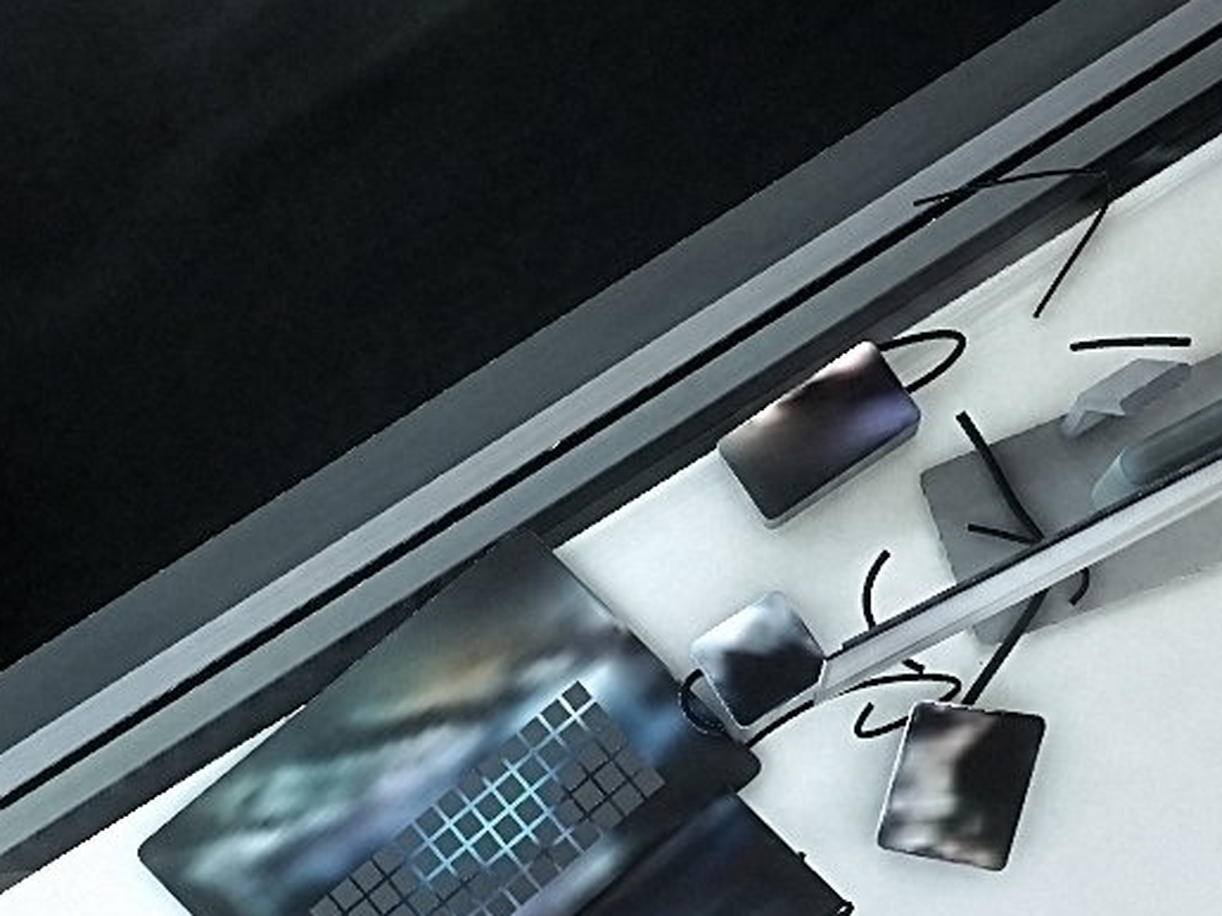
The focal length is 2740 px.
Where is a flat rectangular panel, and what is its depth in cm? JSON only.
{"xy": [1208, 466], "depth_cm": 147.7}
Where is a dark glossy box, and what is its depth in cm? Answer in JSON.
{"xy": [860, 421], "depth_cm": 185.7}
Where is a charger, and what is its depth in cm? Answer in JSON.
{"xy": [983, 753], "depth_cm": 183.7}
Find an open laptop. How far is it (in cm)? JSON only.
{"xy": [489, 748], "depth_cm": 189.6}
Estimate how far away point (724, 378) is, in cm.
207.3
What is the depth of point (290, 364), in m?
2.719
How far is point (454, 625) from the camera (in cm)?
191.0
